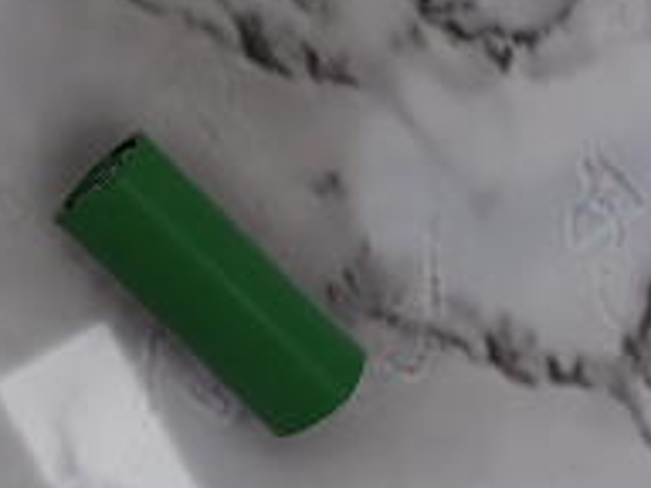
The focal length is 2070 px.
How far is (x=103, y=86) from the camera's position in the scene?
0.199 meters

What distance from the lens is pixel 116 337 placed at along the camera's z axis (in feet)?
0.656

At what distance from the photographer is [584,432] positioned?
8.55 inches

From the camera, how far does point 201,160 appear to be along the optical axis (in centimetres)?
20.2

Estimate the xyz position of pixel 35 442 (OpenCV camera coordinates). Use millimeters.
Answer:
(-27, 19, 198)

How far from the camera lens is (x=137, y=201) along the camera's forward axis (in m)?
0.188

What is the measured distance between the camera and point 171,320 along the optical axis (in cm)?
19.5

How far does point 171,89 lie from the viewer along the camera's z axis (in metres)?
0.201

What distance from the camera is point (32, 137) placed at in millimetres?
197

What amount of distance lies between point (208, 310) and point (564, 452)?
0.152ft

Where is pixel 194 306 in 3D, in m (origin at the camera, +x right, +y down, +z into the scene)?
(-0.012, 0.006, 0.192)
